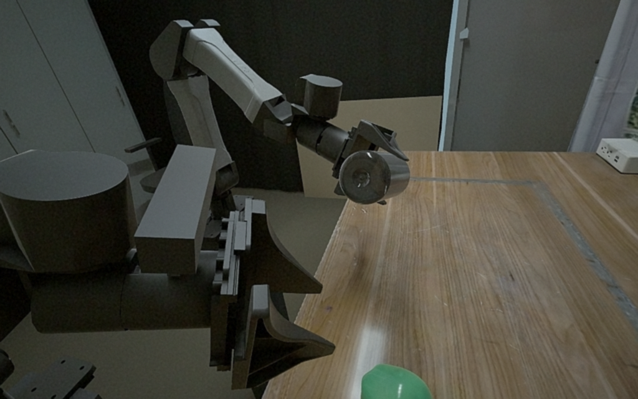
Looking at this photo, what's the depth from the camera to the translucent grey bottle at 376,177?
About 320 mm
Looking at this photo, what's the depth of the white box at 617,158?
About 750 mm
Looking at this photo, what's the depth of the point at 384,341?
About 414 mm
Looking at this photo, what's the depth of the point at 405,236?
About 613 mm
